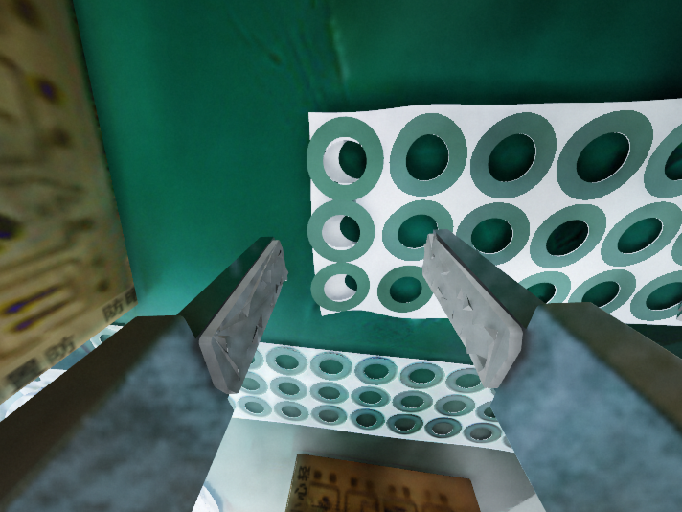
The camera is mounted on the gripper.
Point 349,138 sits 8.7 cm from the camera.
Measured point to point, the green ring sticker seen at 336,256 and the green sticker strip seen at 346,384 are 11.9 cm apart.
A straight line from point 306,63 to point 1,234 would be 12.6 cm long.
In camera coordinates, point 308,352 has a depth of 15.6 cm.
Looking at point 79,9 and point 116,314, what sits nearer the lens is point 79,9.
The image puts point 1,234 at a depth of 8.1 cm.
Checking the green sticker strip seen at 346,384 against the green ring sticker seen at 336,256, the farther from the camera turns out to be the green sticker strip.
